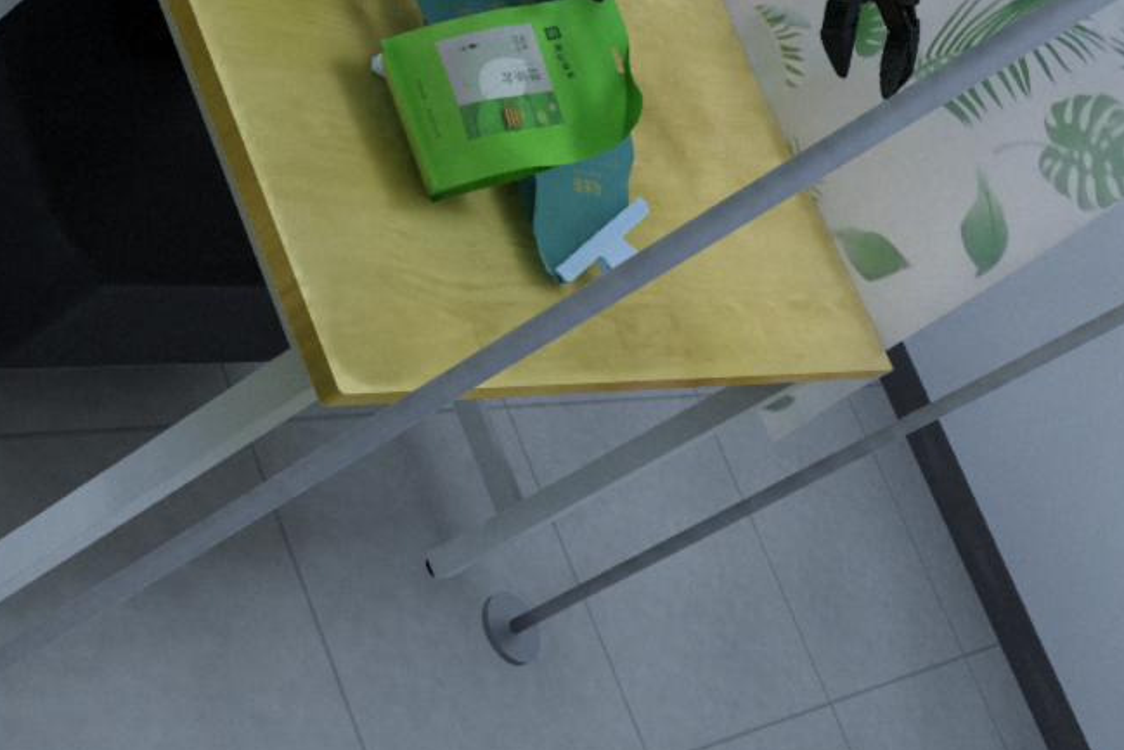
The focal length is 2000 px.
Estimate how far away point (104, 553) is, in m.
2.37
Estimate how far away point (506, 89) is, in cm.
183.2
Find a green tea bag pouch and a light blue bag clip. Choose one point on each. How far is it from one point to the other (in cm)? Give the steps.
Green tea bag pouch: at (567, 92), depth ≈ 186.3 cm
Light blue bag clip: at (608, 243), depth ≈ 198.6 cm
Difference in the image plane ≈ 13.9 cm
Depth difference = 198.6 - 186.3 = 12.3 cm
Distance = √(difference in the image plane² + depth difference²) = √(13.9² + 12.3²) = 18.6 cm
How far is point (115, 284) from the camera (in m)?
2.12
